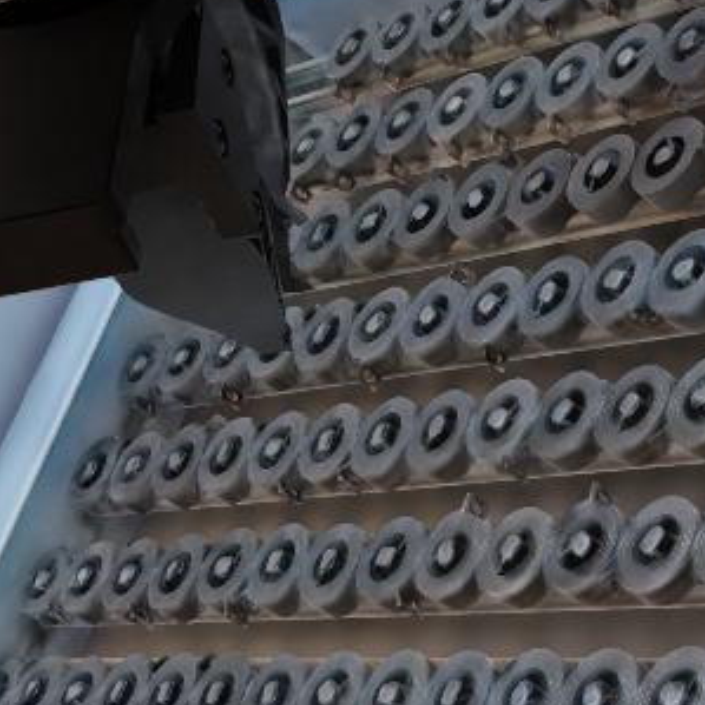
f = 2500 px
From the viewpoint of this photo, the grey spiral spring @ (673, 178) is 56.5 centimetres away.
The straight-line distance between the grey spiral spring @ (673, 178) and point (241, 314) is 15.8 centimetres.
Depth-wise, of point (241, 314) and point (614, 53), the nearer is point (241, 314).
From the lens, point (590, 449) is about 54.0 centimetres away.
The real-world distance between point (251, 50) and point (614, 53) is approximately 18.7 centimetres.
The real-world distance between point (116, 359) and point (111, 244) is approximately 36.7 centimetres.
